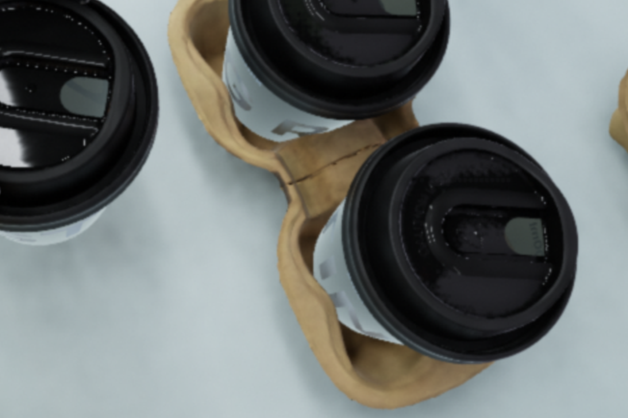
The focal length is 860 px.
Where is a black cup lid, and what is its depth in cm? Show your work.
Position in the image: (455, 302)
Edge pixels: (370, 155), (548, 332)
Span in pixels = √((548 − 370)² + (332 − 155)²) = 251 px
True span ≈ 9.0 cm
Distance = focal length × true span / span in pixels = 860 × 9.0 / 251 = 30.8 cm
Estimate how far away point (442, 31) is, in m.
0.347
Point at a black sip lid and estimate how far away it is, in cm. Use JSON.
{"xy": [16, 113], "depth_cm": 28.0}
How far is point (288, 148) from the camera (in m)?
0.395
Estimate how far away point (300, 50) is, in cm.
32.1
